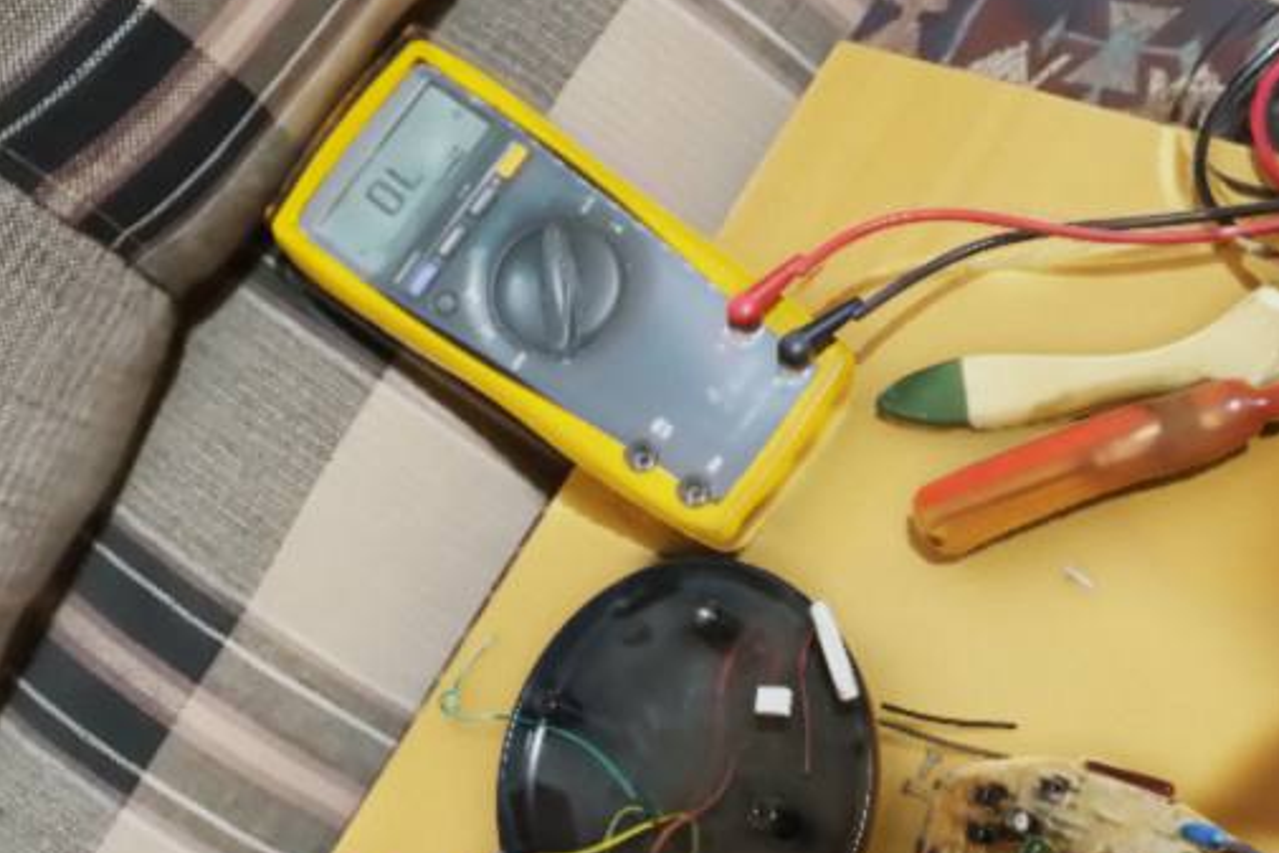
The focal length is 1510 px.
How wide does the yellow multimeter measure? Report lengths in centimetres. Round it.

approximately 8 cm

Next: overall length of the yellow multimeter. Report lengths in centimetres. Round it.

approximately 18 cm

How far would I have to move to get from the orange-red handled screwdriver at 1034,474 to the yellow multimeter at 530,302 in a straight line? Report lengths in centimetres. Round it.

approximately 15 cm

